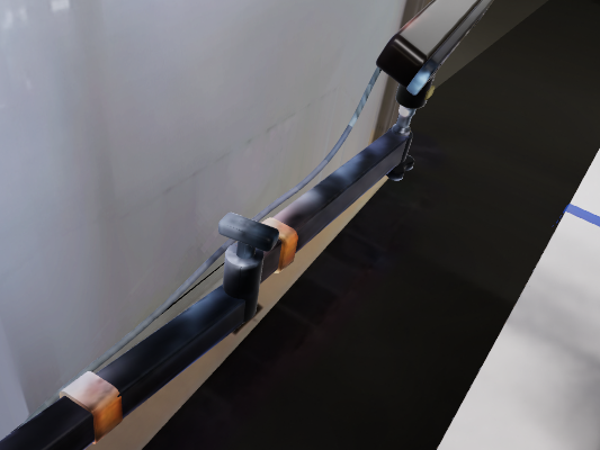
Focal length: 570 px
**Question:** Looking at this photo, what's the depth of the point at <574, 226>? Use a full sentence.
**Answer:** The distance from the camera to the point at <574, 226> is 72.9 cm.

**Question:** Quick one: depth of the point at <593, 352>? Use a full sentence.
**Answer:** The estimated depth of the point at <593, 352> from the camera is 57.0 cm.

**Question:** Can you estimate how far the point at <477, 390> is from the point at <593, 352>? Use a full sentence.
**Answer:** The actual distance between the point at <593, 352> and the point at <477, 390> is close to 14.5 cm.

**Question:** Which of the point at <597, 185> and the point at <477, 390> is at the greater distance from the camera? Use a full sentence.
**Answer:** Checking the point at <597, 185> against the point at <477, 390>, the farther from the camera turns out to be the point at <597, 185>.

